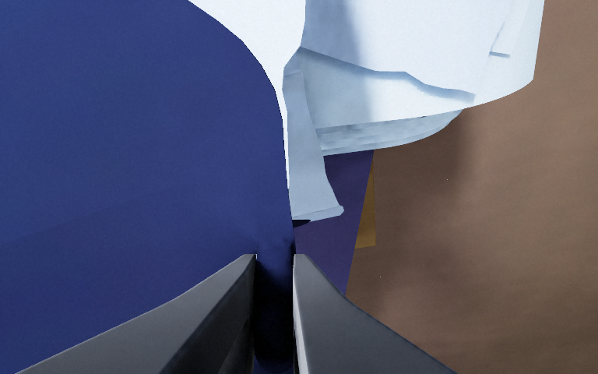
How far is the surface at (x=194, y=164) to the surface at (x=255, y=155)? approximately 1.6 centimeters
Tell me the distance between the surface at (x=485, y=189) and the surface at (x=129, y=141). approximately 137.9 centimeters
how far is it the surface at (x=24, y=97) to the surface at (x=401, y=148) approximately 115.0 centimeters
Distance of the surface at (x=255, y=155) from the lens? approximately 8.5 centimeters
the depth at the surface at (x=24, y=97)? approximately 9.5 centimeters
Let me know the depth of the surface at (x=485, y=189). approximately 127.9 centimeters
